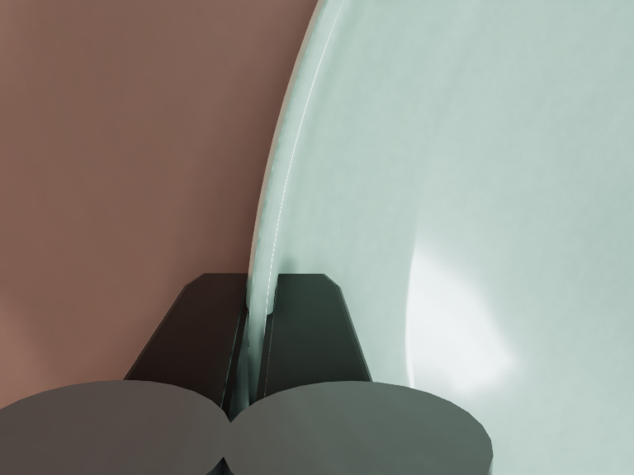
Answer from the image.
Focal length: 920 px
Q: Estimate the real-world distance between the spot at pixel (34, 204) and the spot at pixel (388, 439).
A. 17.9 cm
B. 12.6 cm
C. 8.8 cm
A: C
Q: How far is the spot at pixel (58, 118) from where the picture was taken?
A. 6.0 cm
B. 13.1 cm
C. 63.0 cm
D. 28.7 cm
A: B
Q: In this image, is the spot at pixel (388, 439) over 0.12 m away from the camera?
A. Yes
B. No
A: B
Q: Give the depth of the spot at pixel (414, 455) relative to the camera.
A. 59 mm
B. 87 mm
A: A
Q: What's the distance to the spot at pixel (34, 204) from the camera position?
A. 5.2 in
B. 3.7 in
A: A
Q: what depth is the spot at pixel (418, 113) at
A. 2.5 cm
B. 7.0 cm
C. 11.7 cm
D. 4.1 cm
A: C
